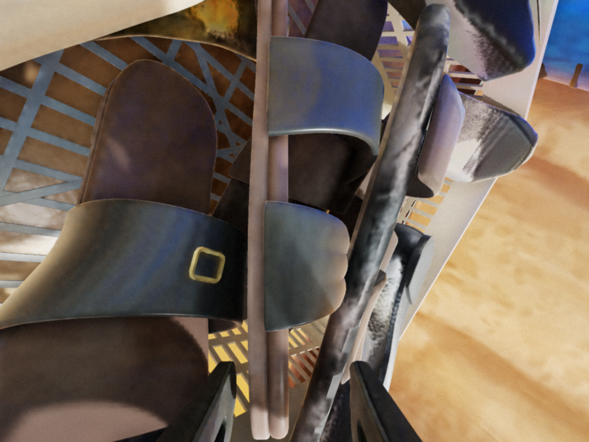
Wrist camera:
Q1. Give me the range from the camera to the brown sandal at (348, 105). A rough figure will do.
A1. 9 centimeters

Q2. Is it more than 30 centimeters from the camera to the white plastic basket at (48, 64)?
A2. nope

Q3. Checking: how far is the shoe at (421, 172) from my camera right now? A rough figure will do.
A3. 10 centimeters

Q4. How far away from the viewer does pixel (185, 82) sit? A rough figure will do.
A4. 15 centimeters

Q5. What distance is pixel (367, 182) from the camera at? A rough figure will do.
A5. 23 centimeters

Q6. From the camera's point of view, is pixel (364, 189) or pixel (95, 251) farther away?
A6. pixel (364, 189)

Q7. Next, the distance between the shoe at (421, 172) and pixel (307, 239). A rough figure will do.
A7. 6 centimeters

Q8. I want to know how far the brown sandal at (348, 105) is from the white plastic basket at (48, 64). A rough figure will do.
A8. 14 centimeters

